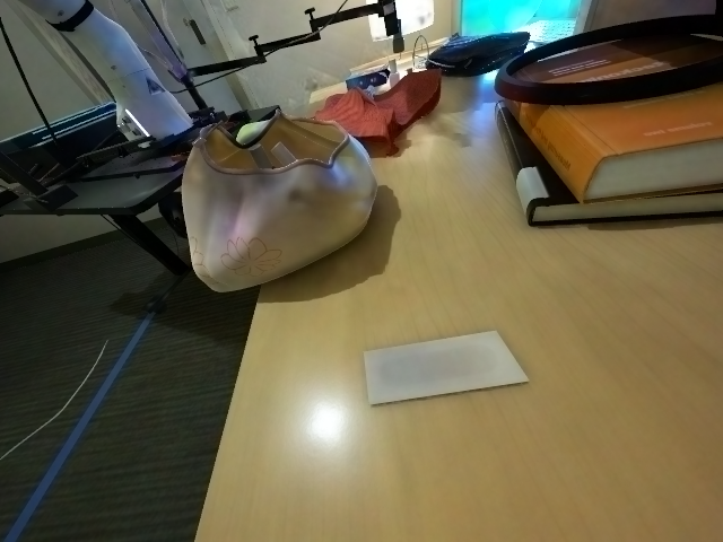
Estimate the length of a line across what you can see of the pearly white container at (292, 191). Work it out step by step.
Real size ≈ 18.7 cm
Edges: (184, 214), (374, 175)
Size in the image = √((374 - 184)² + (214 - 175)²) = 194 px
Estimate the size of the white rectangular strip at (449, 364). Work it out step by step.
Real size ≈ 9.6 cm
Edges: (366, 377), (512, 355)
Size in the image = √((512 - 366)² + (377 - 355)²) = 148 px
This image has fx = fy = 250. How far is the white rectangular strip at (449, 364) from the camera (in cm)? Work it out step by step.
Depth = focal length · real size / size in the image = 250 · 9.6 / 148 = 16.2 cm
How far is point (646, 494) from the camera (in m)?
0.11
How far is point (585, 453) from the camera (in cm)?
12.5
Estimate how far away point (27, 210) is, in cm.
72.8
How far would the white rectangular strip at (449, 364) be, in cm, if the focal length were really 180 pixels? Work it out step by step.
Depth = focal length · real size / size in the image = 180 · 9.6 / 148 = 11.7 cm
